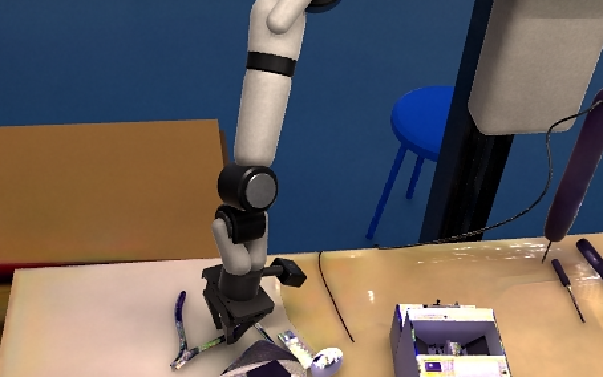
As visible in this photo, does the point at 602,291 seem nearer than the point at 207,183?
Yes

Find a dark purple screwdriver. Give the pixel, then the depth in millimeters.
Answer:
(581, 246), 1328 millimeters

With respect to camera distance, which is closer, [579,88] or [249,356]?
[249,356]

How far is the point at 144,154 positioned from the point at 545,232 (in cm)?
112.0

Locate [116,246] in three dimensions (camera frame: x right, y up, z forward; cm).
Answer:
(-40.6, -12.7, 168.0)

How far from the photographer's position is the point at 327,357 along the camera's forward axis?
1.10m

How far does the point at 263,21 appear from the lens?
971 mm

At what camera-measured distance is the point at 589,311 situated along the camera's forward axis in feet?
4.08

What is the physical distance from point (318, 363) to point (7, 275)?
0.83 m

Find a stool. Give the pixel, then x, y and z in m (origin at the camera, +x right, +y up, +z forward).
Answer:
(420,133), at (0.313, 0.145, 2.066)

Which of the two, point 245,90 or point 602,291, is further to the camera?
point 602,291

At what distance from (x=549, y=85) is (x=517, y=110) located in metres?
0.06

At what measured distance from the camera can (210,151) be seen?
1.94m

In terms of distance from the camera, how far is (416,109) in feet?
7.04

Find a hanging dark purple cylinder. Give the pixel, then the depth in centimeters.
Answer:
(601, 120), 93.4 centimeters

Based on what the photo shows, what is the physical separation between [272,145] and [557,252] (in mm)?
603

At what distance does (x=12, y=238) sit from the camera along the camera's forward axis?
1.68m

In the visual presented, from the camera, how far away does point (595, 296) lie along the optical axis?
4.158ft

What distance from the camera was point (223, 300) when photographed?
1063mm

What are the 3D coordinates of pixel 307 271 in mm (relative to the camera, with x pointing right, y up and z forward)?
(10, -136, 1269)
